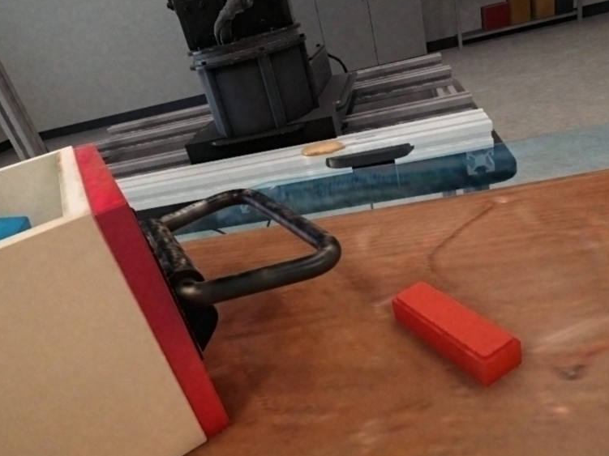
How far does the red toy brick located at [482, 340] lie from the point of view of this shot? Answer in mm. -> 148 millimetres
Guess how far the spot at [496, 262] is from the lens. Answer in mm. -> 201 millimetres
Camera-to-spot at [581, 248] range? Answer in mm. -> 195 millimetres
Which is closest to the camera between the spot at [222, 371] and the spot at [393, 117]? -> The spot at [222, 371]
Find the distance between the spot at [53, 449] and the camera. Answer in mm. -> 132 millimetres
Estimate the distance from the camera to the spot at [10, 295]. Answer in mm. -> 116 millimetres
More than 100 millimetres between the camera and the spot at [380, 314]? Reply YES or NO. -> YES
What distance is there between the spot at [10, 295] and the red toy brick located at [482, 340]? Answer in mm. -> 134 millimetres
